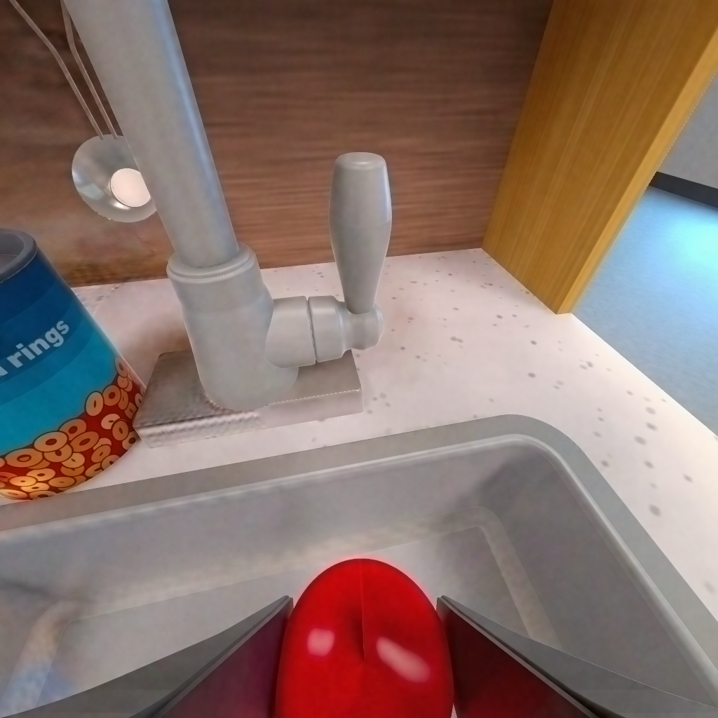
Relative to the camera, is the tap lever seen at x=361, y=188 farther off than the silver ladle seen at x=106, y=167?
Nope

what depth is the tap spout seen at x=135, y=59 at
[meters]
About 0.063m

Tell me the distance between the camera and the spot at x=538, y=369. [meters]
About 0.167m

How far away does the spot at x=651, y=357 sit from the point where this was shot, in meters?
About 1.039m

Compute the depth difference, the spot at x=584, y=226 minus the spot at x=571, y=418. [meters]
About 0.030m

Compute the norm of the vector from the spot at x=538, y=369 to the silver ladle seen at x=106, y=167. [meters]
About 0.256m

